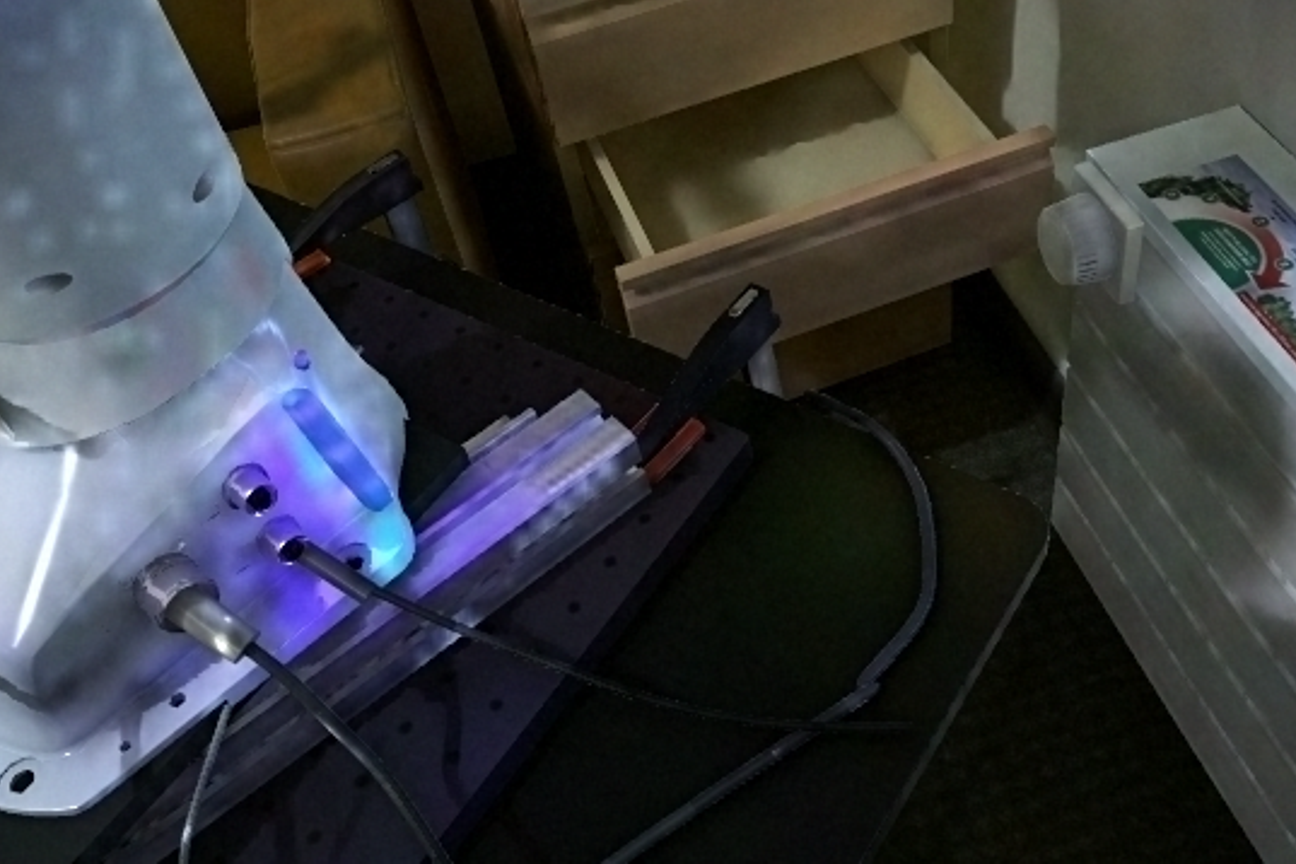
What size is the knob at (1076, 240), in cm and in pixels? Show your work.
Physical size ~ 6.0 cm
Edges: (1063, 200), (1090, 282)
Size in the image = sqrt((1090 - 1063)**2 + (282 - 200)**2) = 86 px
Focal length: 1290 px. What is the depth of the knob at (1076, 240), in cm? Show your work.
Distance = focal length * physical size / size in the image = 1290 * 6.0 / 86 = 90.0 cm
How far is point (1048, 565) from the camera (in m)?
1.41
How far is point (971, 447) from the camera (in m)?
1.53
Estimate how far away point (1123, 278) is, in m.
0.90
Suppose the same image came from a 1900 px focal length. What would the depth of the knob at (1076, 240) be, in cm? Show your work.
Distance = focal length * physical size / size in the image = 1900 * 6.0 / 86 = 132.6 cm
